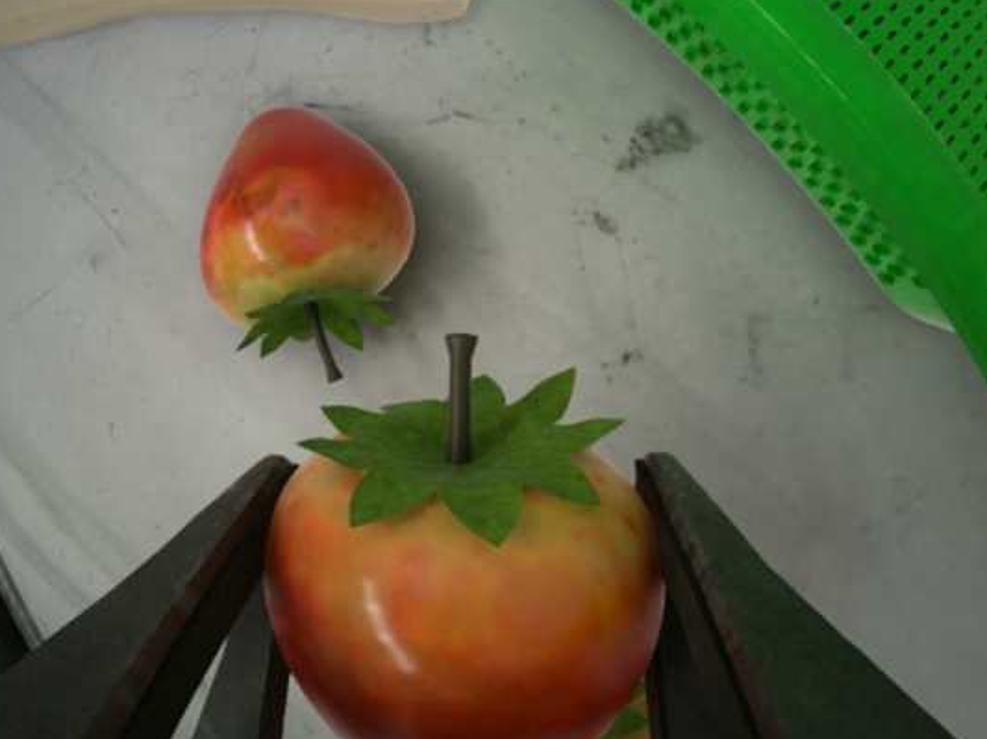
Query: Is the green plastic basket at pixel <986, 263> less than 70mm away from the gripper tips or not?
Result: No
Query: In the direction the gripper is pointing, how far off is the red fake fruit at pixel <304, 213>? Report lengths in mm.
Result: Around 67mm
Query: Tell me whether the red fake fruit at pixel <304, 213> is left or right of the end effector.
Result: Left
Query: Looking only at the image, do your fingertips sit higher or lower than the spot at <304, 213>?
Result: Lower
